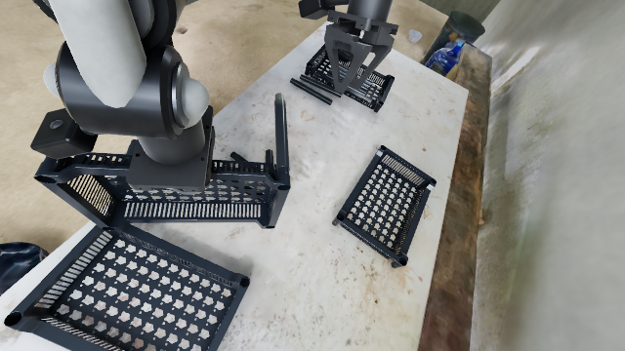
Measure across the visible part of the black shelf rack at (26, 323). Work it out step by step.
Real size ≈ 25.6 cm
Edges: (53, 268), (220, 343)
Size in pixels = √((220 - 53)² + (343 - 268)²) = 183 px
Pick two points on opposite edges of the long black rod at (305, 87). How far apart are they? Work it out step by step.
Real size ≈ 13.9 cm
Edges: (290, 79), (331, 103)
Size in pixels = √((331 - 290)² + (103 - 79)²) = 48 px
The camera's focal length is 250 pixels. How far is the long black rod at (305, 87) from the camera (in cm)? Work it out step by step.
Depth = focal length × real size / size in pixels = 250 × 13.9 / 48 = 72.4 cm
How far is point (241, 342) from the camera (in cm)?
39.7
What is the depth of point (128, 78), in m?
0.13
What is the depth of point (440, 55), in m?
1.76
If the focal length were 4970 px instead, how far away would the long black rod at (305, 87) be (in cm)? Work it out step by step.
Depth = focal length × real size / size in pixels = 4970 × 13.9 / 48 = 1439.2 cm
